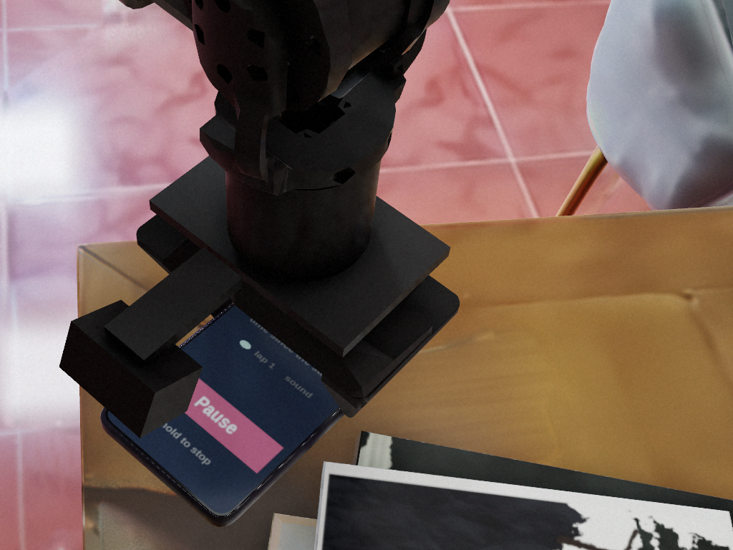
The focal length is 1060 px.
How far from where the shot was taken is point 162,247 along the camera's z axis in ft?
1.457

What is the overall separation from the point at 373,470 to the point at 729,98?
2.260ft

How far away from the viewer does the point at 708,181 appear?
1.104m

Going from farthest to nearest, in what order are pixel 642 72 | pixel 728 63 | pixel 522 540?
pixel 642 72 > pixel 728 63 > pixel 522 540

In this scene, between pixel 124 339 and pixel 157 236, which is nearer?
pixel 124 339

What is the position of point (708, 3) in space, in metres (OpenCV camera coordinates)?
(0.329, -0.261, 1.023)

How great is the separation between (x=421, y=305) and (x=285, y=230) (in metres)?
0.083

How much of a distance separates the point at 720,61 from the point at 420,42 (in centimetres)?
75.3

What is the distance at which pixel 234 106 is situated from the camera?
1.063 ft

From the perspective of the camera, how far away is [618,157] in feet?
3.987

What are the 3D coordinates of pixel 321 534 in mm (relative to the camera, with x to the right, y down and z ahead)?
(-21, 120, 494)

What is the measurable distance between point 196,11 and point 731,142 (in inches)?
33.97

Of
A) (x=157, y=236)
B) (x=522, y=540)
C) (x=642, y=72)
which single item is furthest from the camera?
(x=642, y=72)

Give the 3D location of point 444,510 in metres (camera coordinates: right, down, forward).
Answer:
(0.038, 0.113, 0.512)

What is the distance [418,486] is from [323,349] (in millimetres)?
141

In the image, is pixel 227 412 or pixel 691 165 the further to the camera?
pixel 691 165

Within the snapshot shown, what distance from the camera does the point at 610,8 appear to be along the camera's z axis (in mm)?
1146

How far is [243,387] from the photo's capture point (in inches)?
18.90

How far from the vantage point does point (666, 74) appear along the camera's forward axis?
1083 millimetres

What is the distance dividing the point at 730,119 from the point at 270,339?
2.342 ft

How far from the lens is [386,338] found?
419 mm

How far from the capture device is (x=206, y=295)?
0.380 m

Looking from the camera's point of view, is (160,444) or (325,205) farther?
(160,444)
